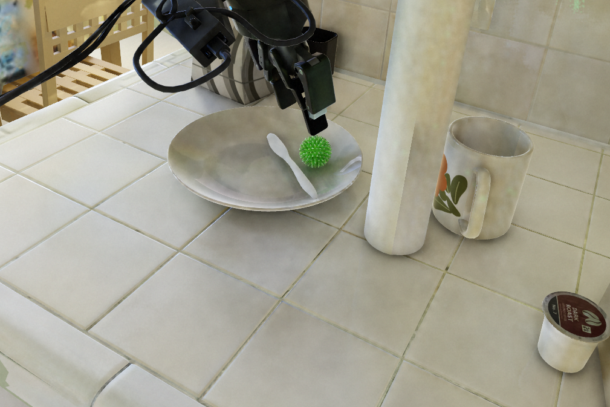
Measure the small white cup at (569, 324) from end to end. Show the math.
Physical size ≈ 5.9 cm
Edge pixels: (542, 357), (590, 300)
Size in pixels = √((590 − 542)² + (357 − 300)²) = 75 px
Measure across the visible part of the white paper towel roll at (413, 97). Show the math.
Physical size ≈ 5.9 cm
Edge pixels: (384, 91), (453, 106)
Size in pixels = √((453 − 384)² + (106 − 91)²) = 71 px
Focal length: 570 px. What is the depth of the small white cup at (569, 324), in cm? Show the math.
Distance from the camera = focal length × physical size ÷ size in pixels = 570 × 5.9 ÷ 75 = 44.8 cm
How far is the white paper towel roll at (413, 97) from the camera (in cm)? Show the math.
Distance from the camera = focal length × physical size ÷ size in pixels = 570 × 5.9 ÷ 71 = 47.4 cm
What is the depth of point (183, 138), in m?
0.659
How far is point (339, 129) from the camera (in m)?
0.697
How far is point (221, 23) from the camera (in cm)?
44.5
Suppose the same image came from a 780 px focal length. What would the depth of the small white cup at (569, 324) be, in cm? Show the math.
Distance from the camera = focal length × physical size ÷ size in pixels = 780 × 5.9 ÷ 75 = 61.4 cm
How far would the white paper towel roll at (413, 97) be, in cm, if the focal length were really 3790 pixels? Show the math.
Distance from the camera = focal length × physical size ÷ size in pixels = 3790 × 5.9 ÷ 71 = 314.9 cm
